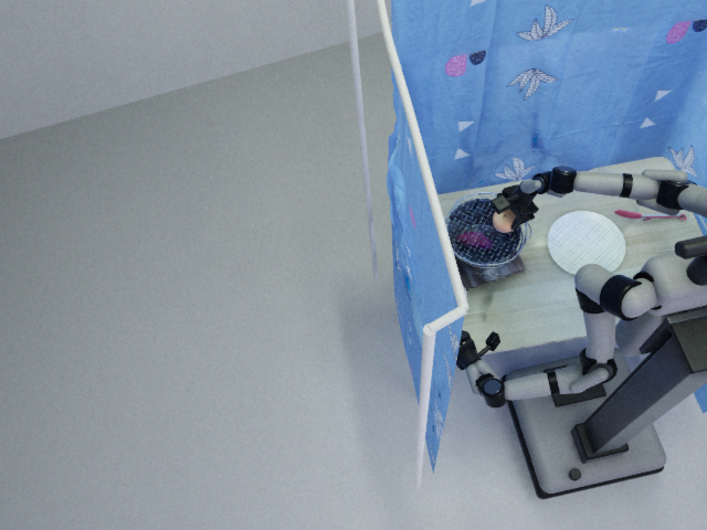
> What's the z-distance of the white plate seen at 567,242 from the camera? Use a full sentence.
The scene depth at the white plate seen at 567,242 is 2.28 m.
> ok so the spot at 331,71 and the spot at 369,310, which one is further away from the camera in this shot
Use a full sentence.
Comparing the spot at 369,310 and the spot at 331,71, the more distant object is the spot at 331,71.
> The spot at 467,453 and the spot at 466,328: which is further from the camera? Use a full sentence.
Seen from the camera, of the spot at 467,453 and the spot at 466,328 the further one is the spot at 467,453.
